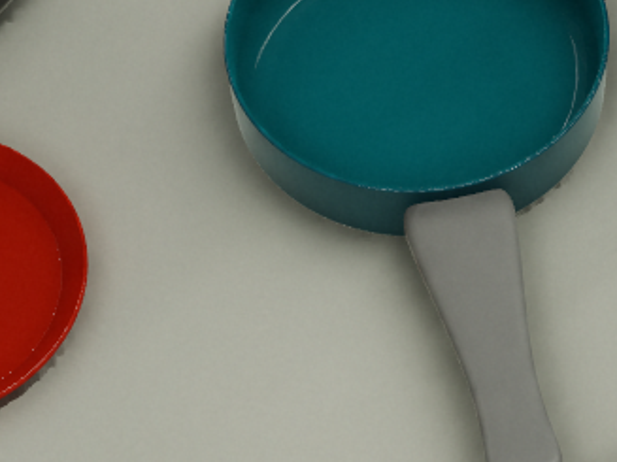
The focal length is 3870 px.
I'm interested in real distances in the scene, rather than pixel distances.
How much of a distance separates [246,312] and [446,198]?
66mm

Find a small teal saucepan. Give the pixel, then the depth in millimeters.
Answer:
(393, 74), 1145 millimeters

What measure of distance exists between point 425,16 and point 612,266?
0.104m

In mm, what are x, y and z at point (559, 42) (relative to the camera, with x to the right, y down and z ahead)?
(74, -56, 1149)

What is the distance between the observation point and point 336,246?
1.116 m

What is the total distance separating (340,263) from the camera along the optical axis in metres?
1.112

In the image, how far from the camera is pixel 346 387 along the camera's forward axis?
108.8 centimetres

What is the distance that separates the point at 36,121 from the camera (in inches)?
45.14

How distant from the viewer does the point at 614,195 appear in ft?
3.676

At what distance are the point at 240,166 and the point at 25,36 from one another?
0.082 m

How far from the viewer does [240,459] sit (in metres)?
1.077

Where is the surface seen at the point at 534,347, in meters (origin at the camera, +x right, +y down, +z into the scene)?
(0.064, 0.033, 1.092)

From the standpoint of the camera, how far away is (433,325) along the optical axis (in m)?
1.099

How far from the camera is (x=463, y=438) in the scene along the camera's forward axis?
1077mm

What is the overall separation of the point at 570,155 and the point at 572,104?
0.025 meters
